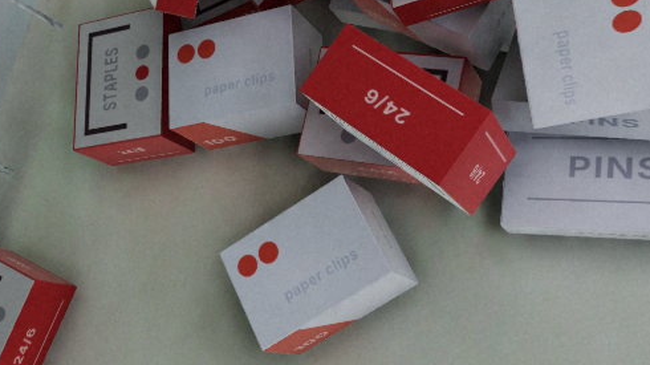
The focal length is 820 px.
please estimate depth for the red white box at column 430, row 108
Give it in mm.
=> Approximately 224mm.
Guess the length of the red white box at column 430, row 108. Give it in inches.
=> About 2.5in, I think.
